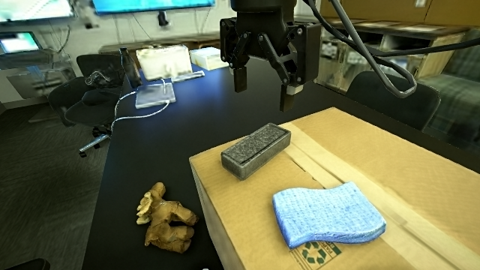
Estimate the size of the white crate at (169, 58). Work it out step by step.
Actual span ≈ 35.6 cm
Edge pixels: (141, 66), (189, 57)
Span in pixels = √((189 - 141)² + (66 - 57)²) = 49 px
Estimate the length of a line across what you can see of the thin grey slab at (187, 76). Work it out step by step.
Actual span ≈ 25.4 cm
Edge pixels: (171, 80), (203, 73)
Span in pixels = √((203 - 171)² + (80 - 73)²) = 33 px
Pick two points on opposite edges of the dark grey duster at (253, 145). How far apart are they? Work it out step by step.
Actual span ≈ 5.6 cm
Edge pixels: (247, 136), (266, 162)
Span in pixels = √((266 - 247)² + (162 - 136)²) = 32 px
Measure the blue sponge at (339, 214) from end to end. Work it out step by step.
Actual span ≈ 11.4 cm
Edge pixels: (277, 221), (377, 210)
Span in pixels = √((377 - 277)² + (221 - 210)²) = 101 px
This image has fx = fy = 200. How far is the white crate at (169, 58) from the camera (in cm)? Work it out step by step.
Distance = focal length · actual span / span in pixels = 200 · 35.6 / 49 = 145.3 cm
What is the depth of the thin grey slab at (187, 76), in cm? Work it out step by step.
Distance = focal length · actual span / span in pixels = 200 · 25.4 / 33 = 153.9 cm
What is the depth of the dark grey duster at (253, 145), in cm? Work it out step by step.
Distance = focal length · actual span / span in pixels = 200 · 5.6 / 32 = 35.0 cm
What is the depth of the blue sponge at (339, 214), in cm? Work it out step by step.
Distance = focal length · actual span / span in pixels = 200 · 11.4 / 101 = 22.6 cm
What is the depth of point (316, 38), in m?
0.210
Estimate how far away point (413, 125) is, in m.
1.008
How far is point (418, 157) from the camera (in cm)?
32.8
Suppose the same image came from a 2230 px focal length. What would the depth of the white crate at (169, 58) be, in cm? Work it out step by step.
Distance = focal length · actual span / span in pixels = 2230 · 35.6 / 49 = 1620.2 cm
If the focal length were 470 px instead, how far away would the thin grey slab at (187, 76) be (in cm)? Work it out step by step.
Distance = focal length · actual span / span in pixels = 470 · 25.4 / 33 = 361.8 cm
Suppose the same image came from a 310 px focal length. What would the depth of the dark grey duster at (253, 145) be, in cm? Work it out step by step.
Distance = focal length · actual span / span in pixels = 310 · 5.6 / 32 = 54.2 cm
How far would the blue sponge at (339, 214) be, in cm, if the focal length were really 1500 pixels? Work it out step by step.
Distance = focal length · actual span / span in pixels = 1500 · 11.4 / 101 = 169.3 cm
